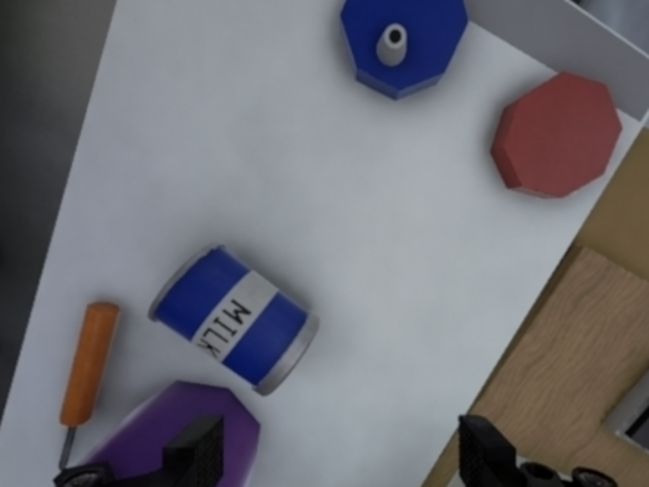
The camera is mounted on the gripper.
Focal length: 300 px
Looking through the camera, the red cover @ (554, 146) is about 15.9 centimetres away.
Of the blue cover @ (403, 15) and the surface at (473, 396), the one sitting further away is the surface at (473, 396).
Taking depth into account, the milk can @ (230, 299) and the blue cover @ (403, 15) are 16.4 centimetres apart.
Comparing the surface at (287, 397) with the milk can @ (230, 299), the object at greater depth is the surface at (287, 397).
The surface at (298, 471) has a depth from the camera of 21.0 centimetres.
The camera sees the surface at (648, 381) at a depth of 20.1 centimetres.
The surface at (208, 52) sits 18.5 centimetres from the camera.
